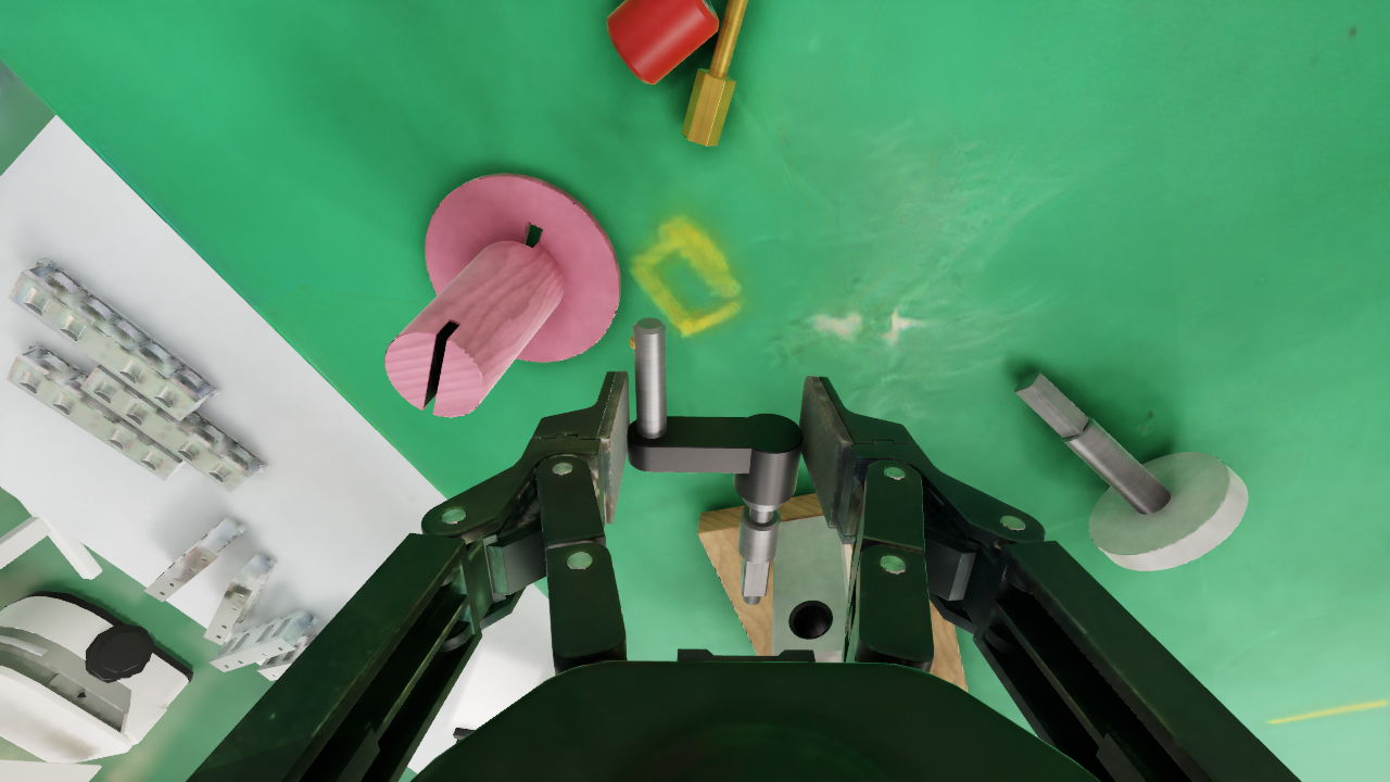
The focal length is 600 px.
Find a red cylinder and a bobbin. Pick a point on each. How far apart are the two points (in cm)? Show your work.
Red cylinder: at (656, 39), depth: about 15.3 cm
Bobbin: at (557, 281), depth: about 20.6 cm
Gap across the image: about 6.4 cm
Depth gap = 20.6 - 15.3 = 5.3 cm
Straight-line distance = sqrt(gap across the image^2 + depth gap^2) = sqrt(6.4^2 + 5.3^2) = 8.3 cm
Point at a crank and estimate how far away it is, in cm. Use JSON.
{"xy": [692, 441], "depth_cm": 15.9}
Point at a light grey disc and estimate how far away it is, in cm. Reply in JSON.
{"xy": [1183, 516], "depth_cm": 19.6}
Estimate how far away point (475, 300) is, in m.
0.168
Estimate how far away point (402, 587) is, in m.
0.087
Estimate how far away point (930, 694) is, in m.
0.070
